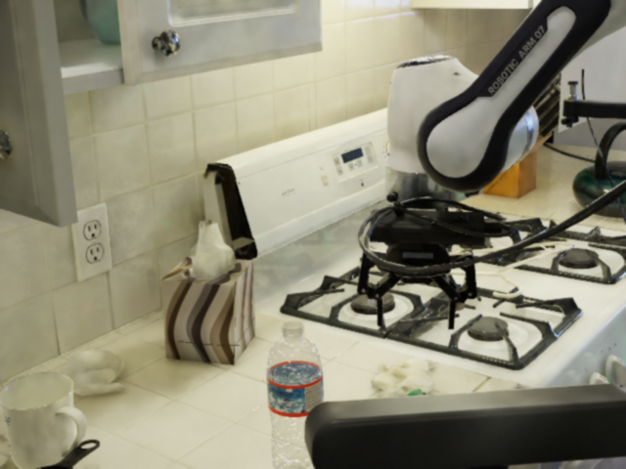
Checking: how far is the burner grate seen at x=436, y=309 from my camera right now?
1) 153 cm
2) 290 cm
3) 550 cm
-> 1
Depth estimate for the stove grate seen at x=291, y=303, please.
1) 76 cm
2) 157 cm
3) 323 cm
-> 2
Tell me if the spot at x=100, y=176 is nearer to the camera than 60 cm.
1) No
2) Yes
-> 1
